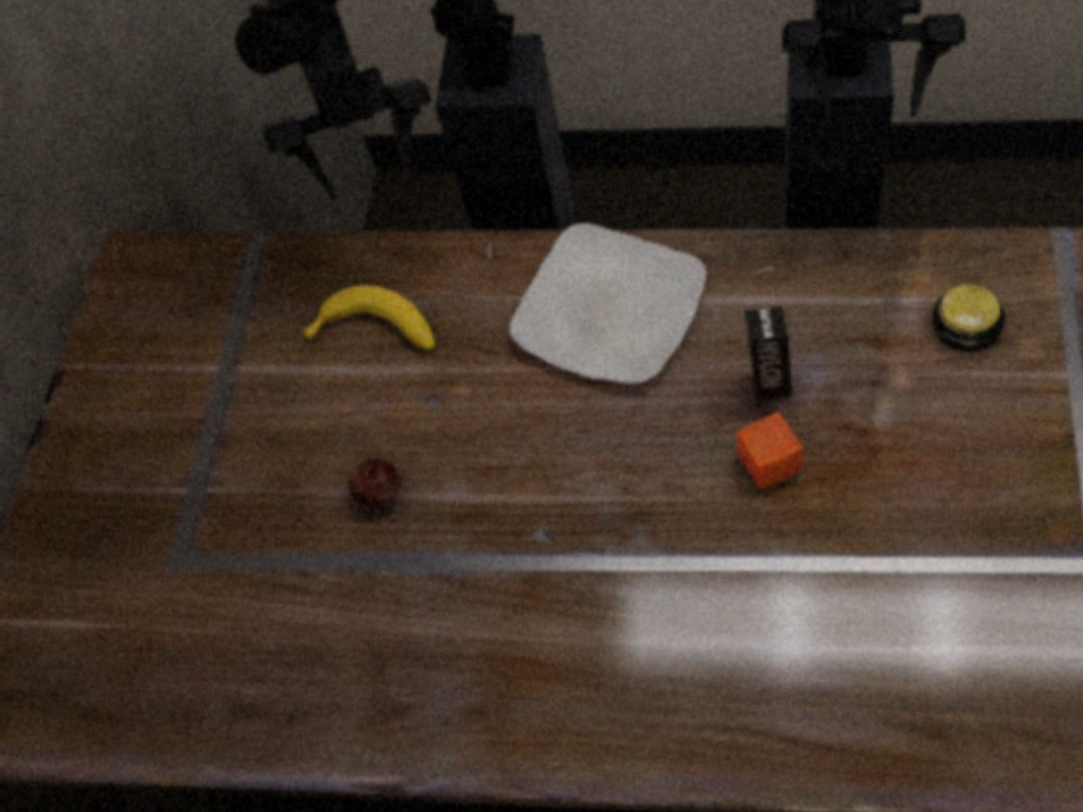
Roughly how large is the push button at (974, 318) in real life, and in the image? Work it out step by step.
Real size ~ 8.3 cm
Edge pixels: (931, 318), (1003, 318)
Apparent size = 1003 - 931 = 72 px
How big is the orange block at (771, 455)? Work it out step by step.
Real size ~ 7.6 cm
Edge pixels: (755, 422), (784, 479)
Apparent size = sqrt((784 - 755)**2 + (479 - 422)**2) = 64 px
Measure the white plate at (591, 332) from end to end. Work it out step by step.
Real size ~ 20.9 cm
Edge pixels: (533, 281), (685, 331)
Apparent size = sqrt((685 - 533)**2 + (331 - 281)**2) = 160 px
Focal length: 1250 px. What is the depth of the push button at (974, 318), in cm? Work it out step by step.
Distance from the camera = focal length * real size / apparent size = 1250 * 8.3 / 72 = 144.1 cm
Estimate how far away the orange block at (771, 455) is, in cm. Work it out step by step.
Distance from the camera = focal length * real size / apparent size = 1250 * 7.6 / 64 = 148.4 cm
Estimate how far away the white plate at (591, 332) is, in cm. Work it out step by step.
Distance from the camera = focal length * real size / apparent size = 1250 * 20.9 / 160 = 163.3 cm
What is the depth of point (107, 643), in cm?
139.8
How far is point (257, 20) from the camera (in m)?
1.268
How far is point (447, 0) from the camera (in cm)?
164.2
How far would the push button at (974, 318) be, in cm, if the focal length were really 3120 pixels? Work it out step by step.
Distance from the camera = focal length * real size / apparent size = 3120 * 8.3 / 72 = 359.7 cm
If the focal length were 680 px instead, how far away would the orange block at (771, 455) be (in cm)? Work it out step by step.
Distance from the camera = focal length * real size / apparent size = 680 * 7.6 / 64 = 80.8 cm
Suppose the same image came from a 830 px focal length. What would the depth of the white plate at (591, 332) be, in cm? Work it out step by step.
Distance from the camera = focal length * real size / apparent size = 830 * 20.9 / 160 = 108.4 cm
